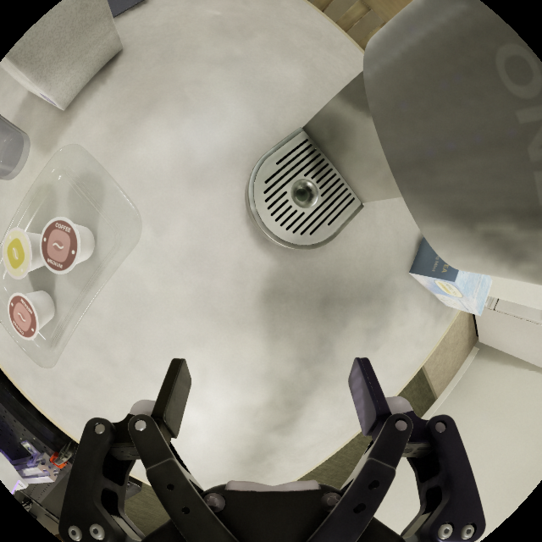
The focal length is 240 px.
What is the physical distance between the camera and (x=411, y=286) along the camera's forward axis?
312 millimetres

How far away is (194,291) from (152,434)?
0.577ft

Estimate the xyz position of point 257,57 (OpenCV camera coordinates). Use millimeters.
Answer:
(-17, -264, 207)

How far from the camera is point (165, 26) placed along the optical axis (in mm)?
165

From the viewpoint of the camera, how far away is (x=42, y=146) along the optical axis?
15.5cm

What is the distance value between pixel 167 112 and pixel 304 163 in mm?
158

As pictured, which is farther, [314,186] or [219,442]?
[219,442]

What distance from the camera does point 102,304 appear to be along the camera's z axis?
207 millimetres

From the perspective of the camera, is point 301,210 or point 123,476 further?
point 301,210

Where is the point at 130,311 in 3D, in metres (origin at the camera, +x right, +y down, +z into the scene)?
(-0.148, 0.042, 0.217)

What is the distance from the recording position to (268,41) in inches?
8.07

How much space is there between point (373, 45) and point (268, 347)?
0.272 m

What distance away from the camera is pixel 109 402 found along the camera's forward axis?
0.219 m

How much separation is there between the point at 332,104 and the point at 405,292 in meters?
0.273

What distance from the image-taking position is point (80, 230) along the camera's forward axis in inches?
6.45

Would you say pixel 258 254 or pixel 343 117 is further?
pixel 258 254

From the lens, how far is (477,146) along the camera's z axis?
0.026 meters
